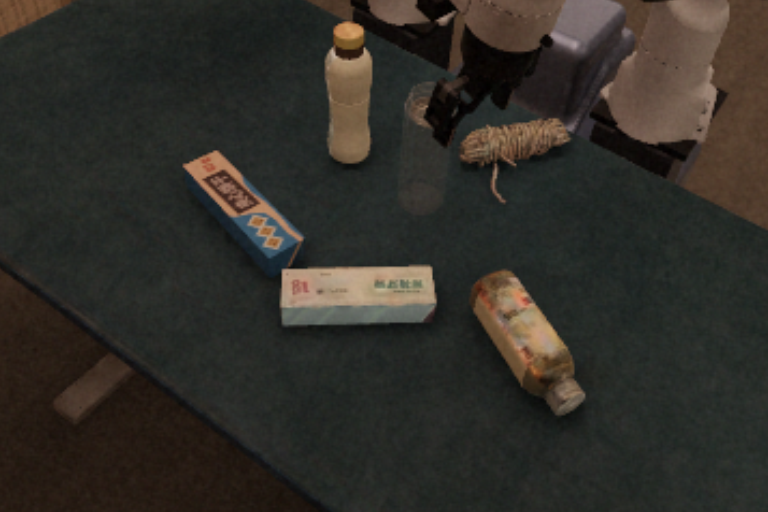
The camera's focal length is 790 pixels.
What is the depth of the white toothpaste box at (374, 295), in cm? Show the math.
Physical span: about 18.6 cm
Opposite edges: (281, 295), (434, 295)
Span in the image = 434 - 281 = 153 px
Depth = focal length * physical span / span in the image = 790 * 18.6 / 153 = 96.0 cm
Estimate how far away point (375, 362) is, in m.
0.946
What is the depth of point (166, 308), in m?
0.972
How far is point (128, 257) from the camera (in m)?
1.022
